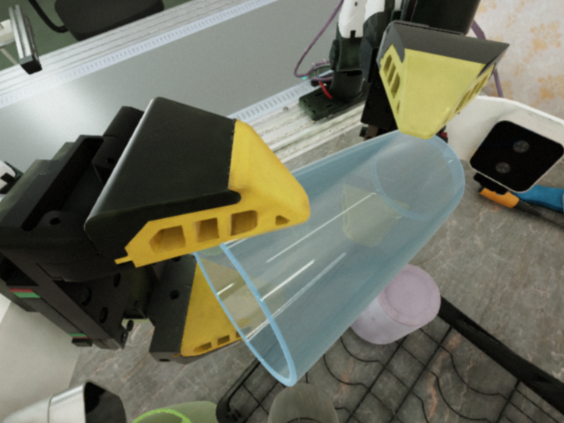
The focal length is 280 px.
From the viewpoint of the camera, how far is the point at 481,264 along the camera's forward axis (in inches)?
17.39

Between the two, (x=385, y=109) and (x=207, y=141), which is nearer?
(x=207, y=141)

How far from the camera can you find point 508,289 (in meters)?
0.424

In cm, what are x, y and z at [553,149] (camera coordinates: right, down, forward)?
(16.3, -3.7, 17.2)

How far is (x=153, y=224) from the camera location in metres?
0.075

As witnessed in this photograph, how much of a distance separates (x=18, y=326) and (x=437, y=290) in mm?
307

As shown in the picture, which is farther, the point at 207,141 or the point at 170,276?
the point at 170,276

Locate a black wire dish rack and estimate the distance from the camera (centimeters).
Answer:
[526, 370], 32.8 centimeters

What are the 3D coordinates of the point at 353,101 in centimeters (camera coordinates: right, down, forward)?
(14.8, -22.9, 59.1)

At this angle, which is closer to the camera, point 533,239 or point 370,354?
point 370,354

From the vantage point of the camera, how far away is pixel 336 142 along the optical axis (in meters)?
0.560

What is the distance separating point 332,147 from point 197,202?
0.510 m

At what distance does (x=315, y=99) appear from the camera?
596mm

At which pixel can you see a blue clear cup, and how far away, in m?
(291,301), 0.091 m

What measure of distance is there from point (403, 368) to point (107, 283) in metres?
0.405

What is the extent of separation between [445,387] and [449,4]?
16.81 inches

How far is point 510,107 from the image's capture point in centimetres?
19.6

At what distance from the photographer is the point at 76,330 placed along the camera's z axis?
0.106 metres

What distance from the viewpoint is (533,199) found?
0.471 m
